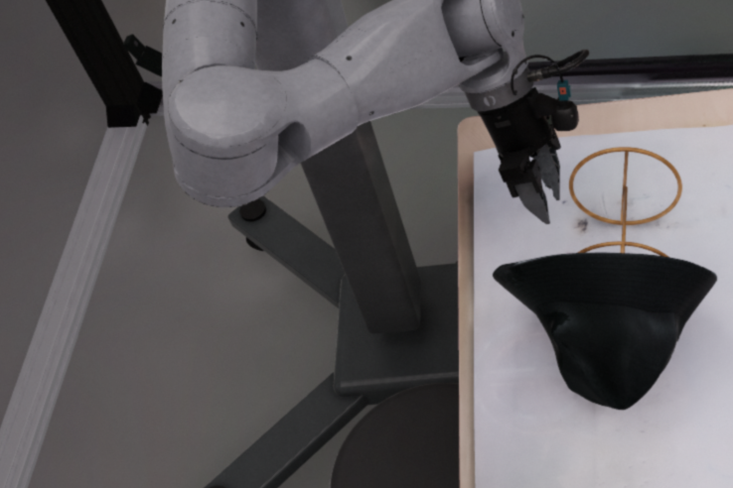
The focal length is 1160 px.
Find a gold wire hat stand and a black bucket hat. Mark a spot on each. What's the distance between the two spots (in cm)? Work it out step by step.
Gold wire hat stand: pixel (674, 203), depth ≈ 168.8 cm
Black bucket hat: pixel (592, 335), depth ≈ 144.2 cm
Gap in the image plane ≈ 22.2 cm
Depth gap = 168.8 − 144.2 = 24.6 cm
Total distance = √(gap in the image plane² + depth gap²) = √(22.2² + 24.6²) = 33.1 cm
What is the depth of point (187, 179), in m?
1.104
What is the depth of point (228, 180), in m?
1.090
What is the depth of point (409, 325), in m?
2.149
